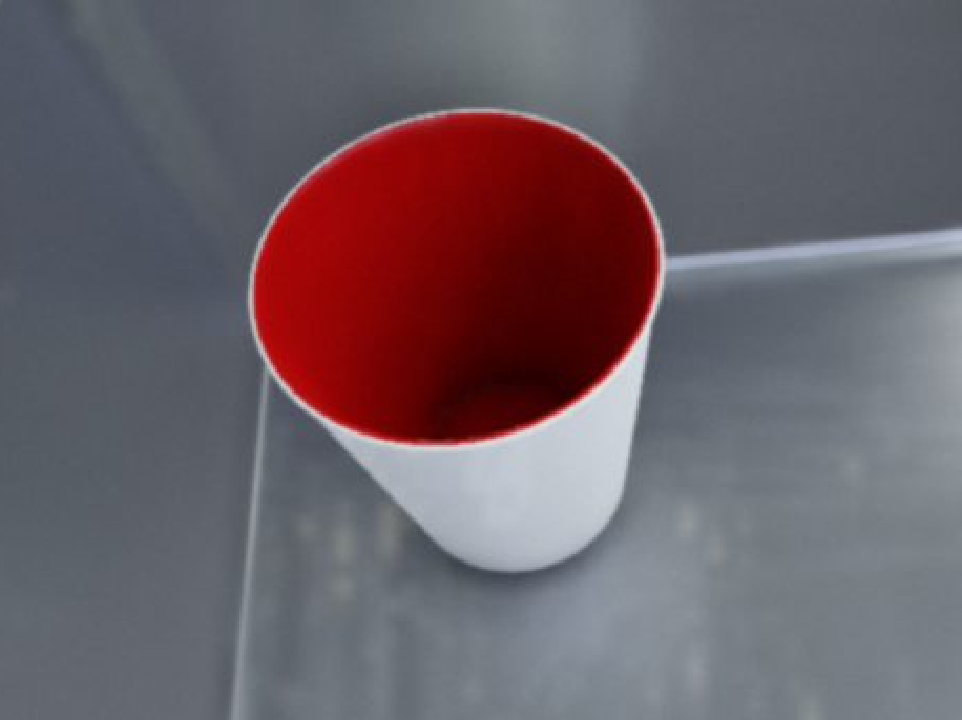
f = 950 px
More than 20 cm wide: is that true of the cup? Yes or no?
Answer: no
What depth would a depth sensor at the camera report for the cup? In cm, please.
Answer: Approximately 25.5 cm.
